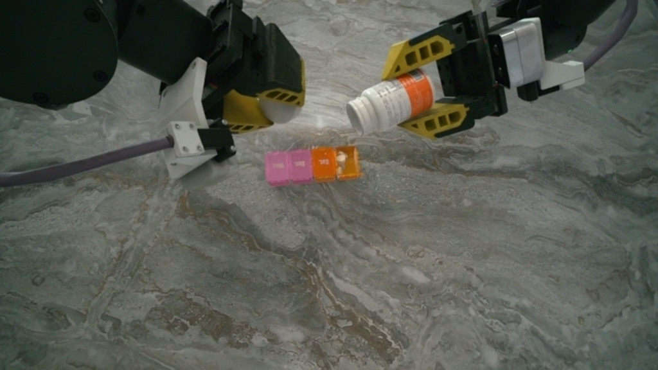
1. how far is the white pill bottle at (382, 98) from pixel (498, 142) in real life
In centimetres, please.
Close to 22.2 centimeters.
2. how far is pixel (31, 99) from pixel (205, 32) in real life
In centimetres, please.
Close to 11.5 centimeters.
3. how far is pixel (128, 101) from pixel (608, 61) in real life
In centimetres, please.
Close to 70.4 centimeters.
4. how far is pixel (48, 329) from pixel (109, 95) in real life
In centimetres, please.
Close to 30.5 centimeters.
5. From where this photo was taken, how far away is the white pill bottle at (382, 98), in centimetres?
I'd estimate 28.1 centimeters.
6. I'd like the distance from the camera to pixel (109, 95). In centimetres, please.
Roughly 44.0 centimeters.
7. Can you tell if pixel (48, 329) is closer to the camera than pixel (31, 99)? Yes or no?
no
